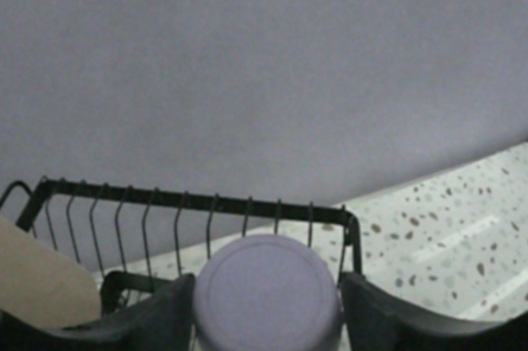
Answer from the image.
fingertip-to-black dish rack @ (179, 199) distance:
0.128 meters
